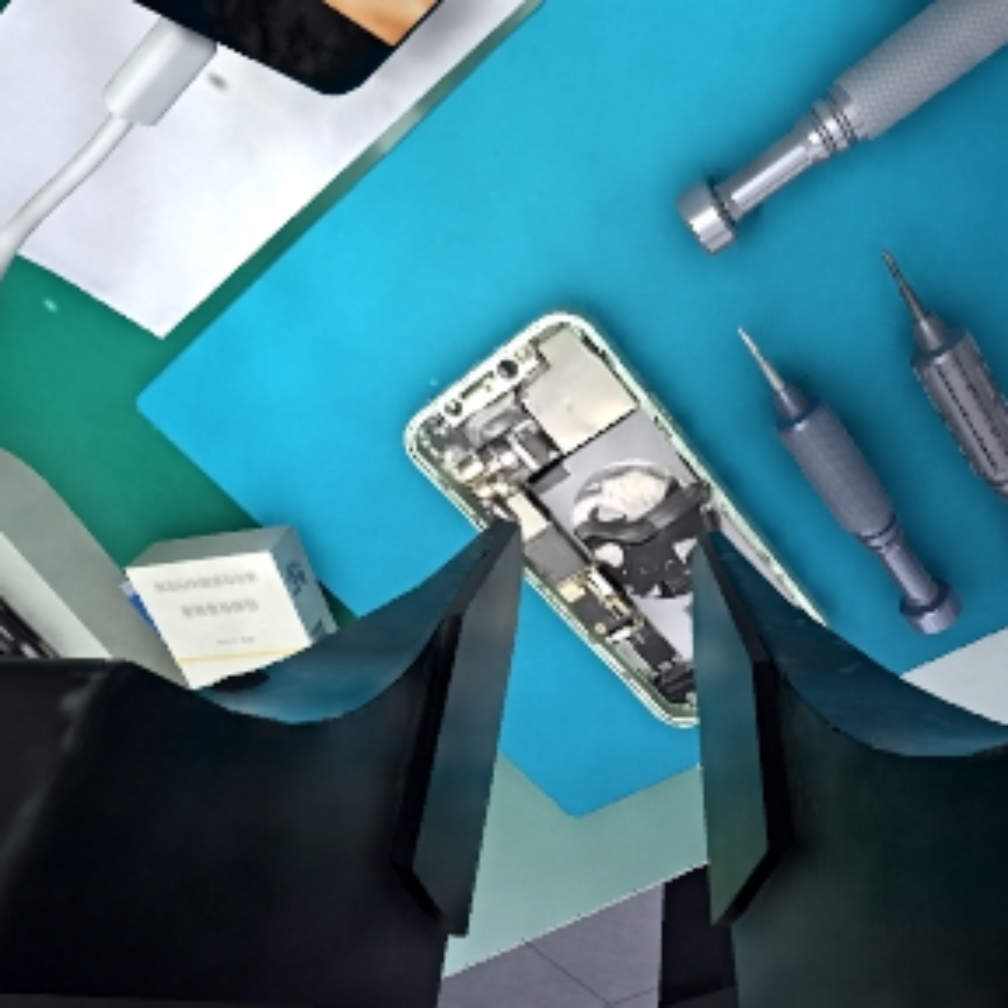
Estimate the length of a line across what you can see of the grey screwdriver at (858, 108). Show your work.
Physical size ≈ 1.5 cm
Edges: (836, 79), (878, 135)
Size in the image = √((878 − 836)² + (135 − 79)²) = 70 px
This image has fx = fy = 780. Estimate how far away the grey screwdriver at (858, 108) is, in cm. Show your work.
Distance from the camera = focal length × physical size ÷ size in the image = 780 × 1.5 ÷ 70 = 16.7 cm
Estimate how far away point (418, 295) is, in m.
0.218
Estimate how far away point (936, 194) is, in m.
0.193
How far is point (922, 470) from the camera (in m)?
0.231
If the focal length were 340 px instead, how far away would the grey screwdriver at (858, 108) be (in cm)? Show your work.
Distance from the camera = focal length × physical size ÷ size in the image = 340 × 1.5 ÷ 70 = 7.3 cm
